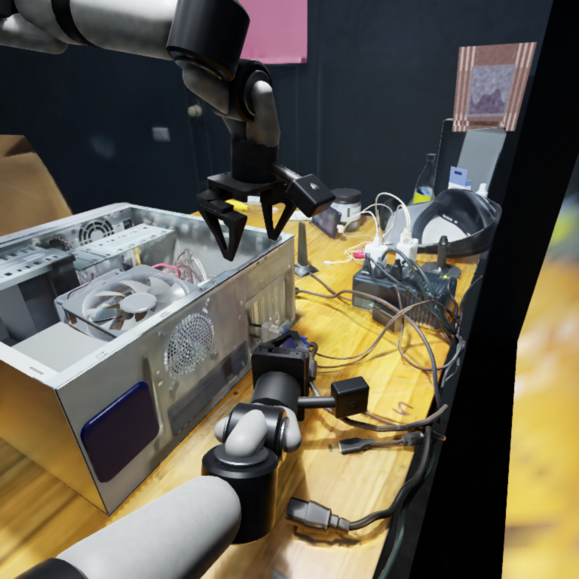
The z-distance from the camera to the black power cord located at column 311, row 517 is 36.5 cm.
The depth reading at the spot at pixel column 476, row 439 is 77.1 cm.
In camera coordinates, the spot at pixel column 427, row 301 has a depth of 59.6 cm.
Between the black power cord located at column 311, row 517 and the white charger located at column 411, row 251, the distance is 48.9 cm.
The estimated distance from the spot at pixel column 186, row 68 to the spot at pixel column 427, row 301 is 45.7 cm.
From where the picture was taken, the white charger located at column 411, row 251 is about 70.2 cm away.
